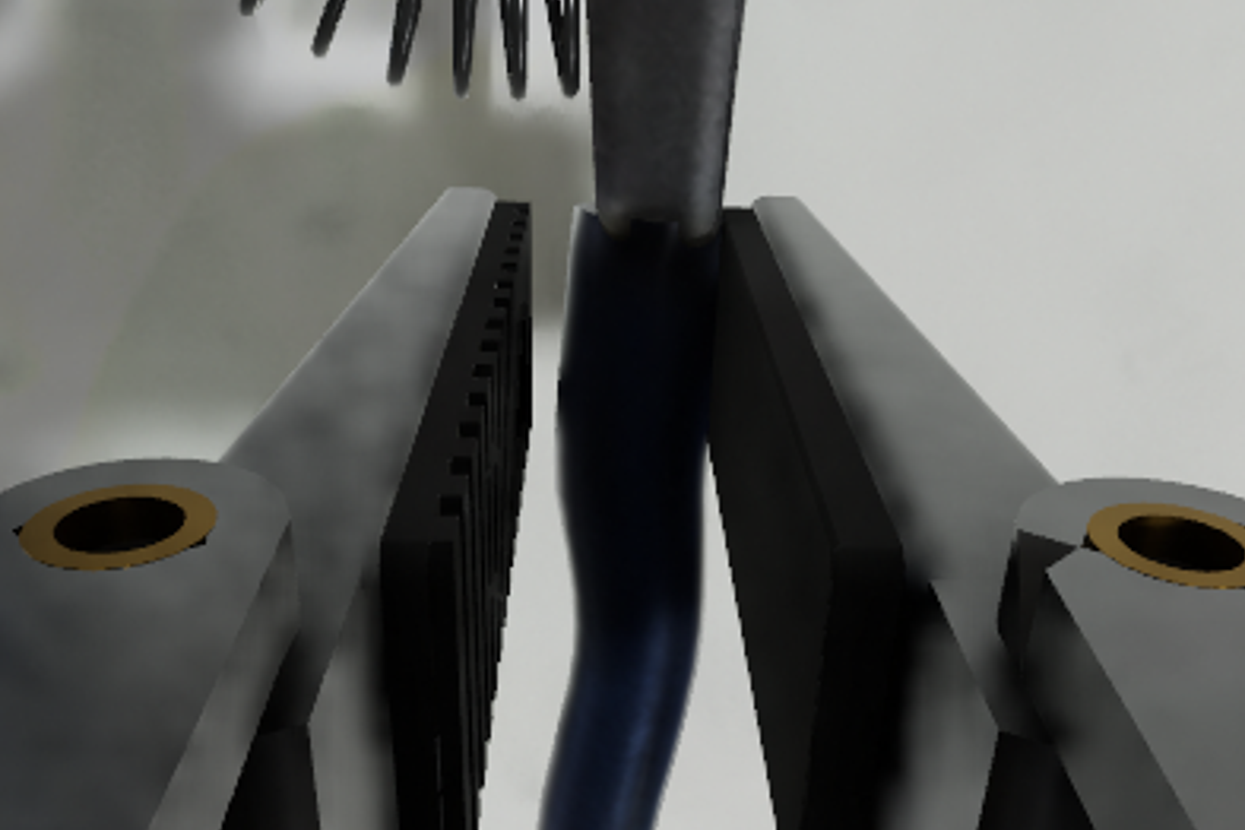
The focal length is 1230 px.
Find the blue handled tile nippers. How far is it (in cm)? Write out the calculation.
Position in the image: (609, 717)
Edges: (560, 523), (706, 532)
Apparent span = √((706 − 560)² + (532 − 523)²) = 146 px
Real span ≈ 1.4 cm
Distance from the camera = focal length × real span / apparent span = 1230 × 1.4 / 146 = 11.8 cm
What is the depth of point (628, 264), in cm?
9.9
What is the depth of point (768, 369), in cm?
7.2
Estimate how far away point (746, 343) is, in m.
0.083
